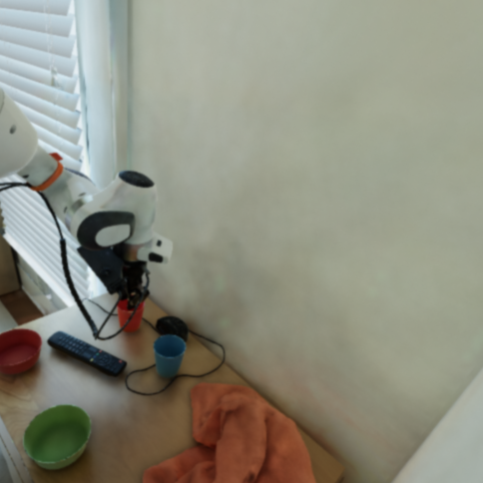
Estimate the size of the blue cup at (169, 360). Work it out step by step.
Actual span ≈ 10.2 cm
Opposite edges: (169, 335), (169, 377)
Span in the image = 377 - 335 = 42 px
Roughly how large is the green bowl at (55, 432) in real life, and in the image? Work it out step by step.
Actual span ≈ 12.0 cm
Opposite edges: (37, 414), (79, 456)
Span in the image = √((79 - 37)² + (456 - 414)²) = 59 px
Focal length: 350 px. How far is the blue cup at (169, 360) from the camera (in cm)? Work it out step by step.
Distance from the camera = focal length × actual span / span in the image = 350 × 10.2 / 42 = 85.0 cm
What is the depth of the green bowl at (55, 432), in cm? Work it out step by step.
Distance from the camera = focal length × actual span / span in the image = 350 × 12.0 / 59 = 71.2 cm
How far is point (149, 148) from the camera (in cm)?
91.3
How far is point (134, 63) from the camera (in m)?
0.854
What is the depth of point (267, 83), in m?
0.620
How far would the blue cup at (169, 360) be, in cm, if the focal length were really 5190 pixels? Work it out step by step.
Distance from the camera = focal length × actual span / span in the image = 5190 × 10.2 / 42 = 1260.4 cm
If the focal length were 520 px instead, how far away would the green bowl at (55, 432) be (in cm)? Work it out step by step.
Distance from the camera = focal length × actual span / span in the image = 520 × 12.0 / 59 = 105.8 cm
